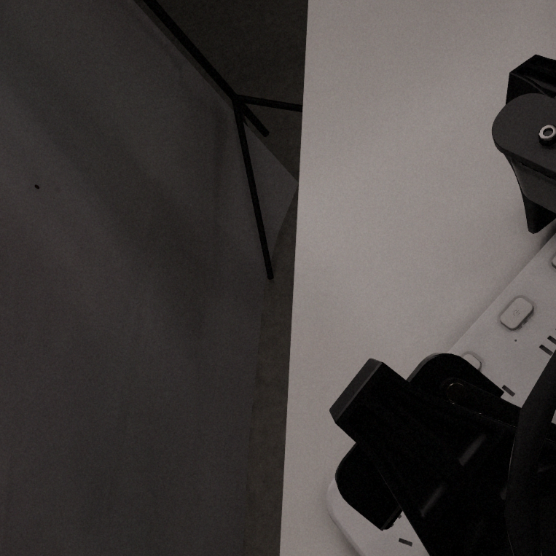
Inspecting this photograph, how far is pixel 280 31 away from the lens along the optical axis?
1773mm

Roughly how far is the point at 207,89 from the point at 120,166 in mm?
282

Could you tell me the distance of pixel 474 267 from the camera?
33.2 cm

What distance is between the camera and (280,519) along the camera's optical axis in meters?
1.122

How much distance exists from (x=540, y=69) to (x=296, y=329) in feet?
0.728

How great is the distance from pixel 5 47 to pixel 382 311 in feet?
2.533

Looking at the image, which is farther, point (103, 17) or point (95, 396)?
point (103, 17)

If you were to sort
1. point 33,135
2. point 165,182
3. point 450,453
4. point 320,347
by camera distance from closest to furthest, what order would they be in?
point 450,453
point 320,347
point 33,135
point 165,182

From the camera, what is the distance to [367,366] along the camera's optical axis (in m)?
0.144

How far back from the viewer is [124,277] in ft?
3.250

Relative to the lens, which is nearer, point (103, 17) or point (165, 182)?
point (103, 17)

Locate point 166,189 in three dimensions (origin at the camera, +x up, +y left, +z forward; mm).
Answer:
(175, 222, 1112)

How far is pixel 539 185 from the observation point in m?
0.180

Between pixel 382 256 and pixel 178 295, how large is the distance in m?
0.787

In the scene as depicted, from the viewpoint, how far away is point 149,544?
3.018ft

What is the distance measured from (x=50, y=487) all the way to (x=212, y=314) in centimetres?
50.3

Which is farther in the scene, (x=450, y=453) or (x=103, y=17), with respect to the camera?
(x=103, y=17)

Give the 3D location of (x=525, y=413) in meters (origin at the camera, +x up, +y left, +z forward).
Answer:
(-0.020, -0.036, 0.072)

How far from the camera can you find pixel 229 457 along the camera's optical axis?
1.161 meters

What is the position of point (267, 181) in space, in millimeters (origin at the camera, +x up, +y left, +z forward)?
(240, 21, 1372)

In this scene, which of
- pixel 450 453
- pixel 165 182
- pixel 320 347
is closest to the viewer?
pixel 450 453

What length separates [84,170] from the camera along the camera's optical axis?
0.954m

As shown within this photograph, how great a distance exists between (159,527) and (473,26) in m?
0.923
